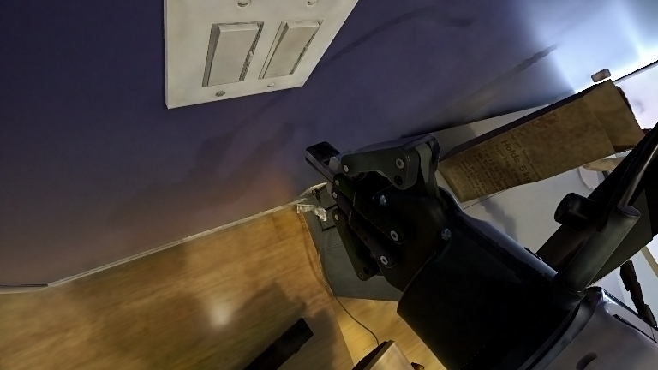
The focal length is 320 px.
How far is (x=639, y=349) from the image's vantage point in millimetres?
81

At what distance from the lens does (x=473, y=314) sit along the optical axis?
142mm

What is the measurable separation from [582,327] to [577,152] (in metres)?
0.61

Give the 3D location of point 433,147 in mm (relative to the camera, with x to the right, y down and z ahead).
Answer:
(56, -20, 171)

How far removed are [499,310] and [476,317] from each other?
10mm

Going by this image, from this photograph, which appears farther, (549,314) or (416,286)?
(416,286)

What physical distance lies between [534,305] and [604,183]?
0.10 m

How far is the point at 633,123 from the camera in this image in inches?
22.05

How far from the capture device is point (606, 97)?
568 millimetres

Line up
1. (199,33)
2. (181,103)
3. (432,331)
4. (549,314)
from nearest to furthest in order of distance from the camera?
1. (549,314)
2. (432,331)
3. (199,33)
4. (181,103)

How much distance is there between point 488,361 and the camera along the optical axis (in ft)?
0.45

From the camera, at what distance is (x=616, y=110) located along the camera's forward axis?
22.39 inches

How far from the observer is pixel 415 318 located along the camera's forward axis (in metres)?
0.16

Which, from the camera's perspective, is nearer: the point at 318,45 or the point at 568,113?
the point at 318,45

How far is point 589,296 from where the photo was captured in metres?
0.14

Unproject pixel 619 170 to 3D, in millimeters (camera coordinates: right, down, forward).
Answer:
(160, -8, 176)
